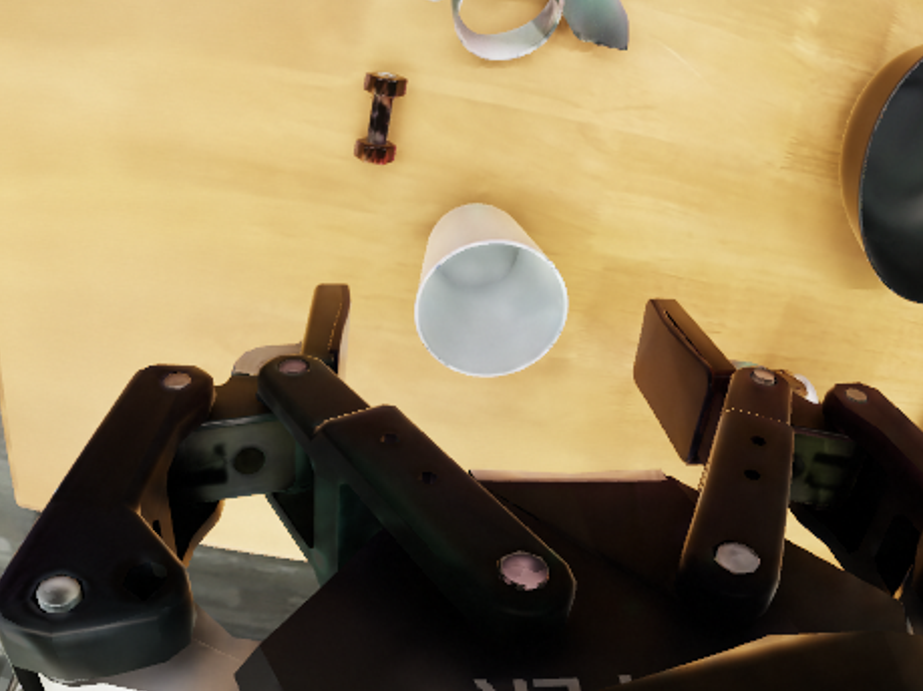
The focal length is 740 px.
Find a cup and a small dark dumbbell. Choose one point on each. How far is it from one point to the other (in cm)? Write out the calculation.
Cup: at (483, 324), depth ≈ 41.4 cm
Small dark dumbbell: at (379, 135), depth ≈ 39.0 cm
Gap across the image ≈ 11.8 cm
Depth gap = 41.4 − 39.0 = 2.4 cm
Straight-line distance = √(gap across the image² + depth gap²) = √(11.8² + 2.4²) = 12.0 cm
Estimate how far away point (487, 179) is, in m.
0.42
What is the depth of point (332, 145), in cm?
40.9
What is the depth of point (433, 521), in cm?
8.0
